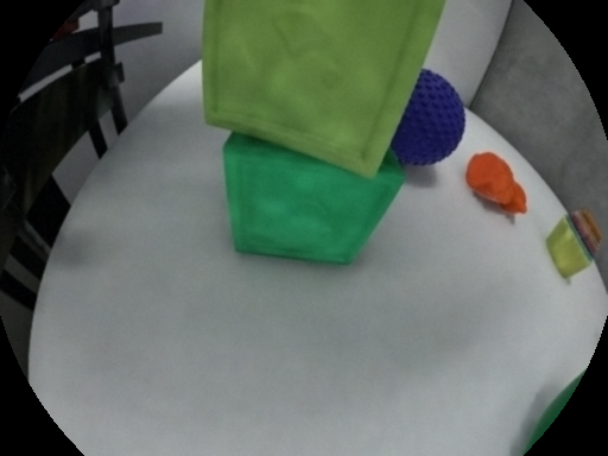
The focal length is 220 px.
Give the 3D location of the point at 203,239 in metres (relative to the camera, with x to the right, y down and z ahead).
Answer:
(-0.048, 0.005, 0.096)

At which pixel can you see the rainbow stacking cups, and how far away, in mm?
(549, 245), 158 mm

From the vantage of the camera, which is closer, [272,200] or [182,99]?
[272,200]

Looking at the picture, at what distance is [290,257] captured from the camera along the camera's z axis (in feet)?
0.309

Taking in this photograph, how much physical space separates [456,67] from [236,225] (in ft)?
3.730

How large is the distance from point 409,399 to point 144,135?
252 millimetres

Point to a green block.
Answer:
[333, 220]

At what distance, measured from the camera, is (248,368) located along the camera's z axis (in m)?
0.066

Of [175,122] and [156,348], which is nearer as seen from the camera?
[156,348]

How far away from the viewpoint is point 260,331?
75mm

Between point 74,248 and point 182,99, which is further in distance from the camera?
point 182,99

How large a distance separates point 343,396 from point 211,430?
5.0cm

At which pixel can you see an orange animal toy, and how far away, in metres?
(486,169), 0.162 metres

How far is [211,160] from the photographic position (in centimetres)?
13.2

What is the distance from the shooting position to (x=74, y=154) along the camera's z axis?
565mm

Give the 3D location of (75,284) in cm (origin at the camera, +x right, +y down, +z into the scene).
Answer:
(-11.4, 2.8, 6.3)

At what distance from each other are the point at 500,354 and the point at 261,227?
154 millimetres

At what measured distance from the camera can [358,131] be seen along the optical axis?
46mm

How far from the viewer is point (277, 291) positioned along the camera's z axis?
0.286ft

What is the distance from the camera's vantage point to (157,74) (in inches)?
19.44
